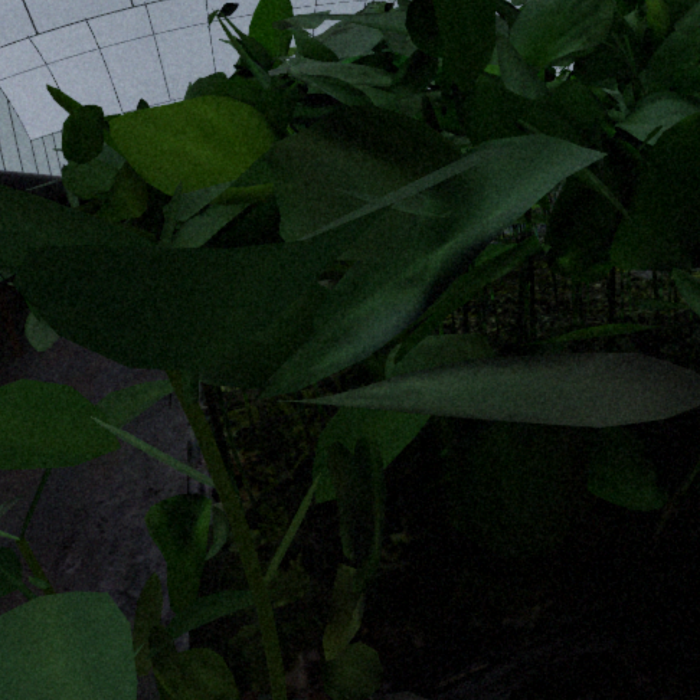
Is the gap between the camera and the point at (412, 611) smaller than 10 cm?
no
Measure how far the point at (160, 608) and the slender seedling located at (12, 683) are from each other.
Roughly 6.3 cm in a straight line.
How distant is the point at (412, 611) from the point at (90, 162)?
Roughly 18.1 cm in a straight line.
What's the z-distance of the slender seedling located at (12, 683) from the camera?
I'd estimate 4.2 cm.
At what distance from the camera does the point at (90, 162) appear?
14.9 cm from the camera.
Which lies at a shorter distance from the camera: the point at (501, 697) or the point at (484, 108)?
The point at (484, 108).
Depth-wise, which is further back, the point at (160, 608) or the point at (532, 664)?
It's the point at (532, 664).
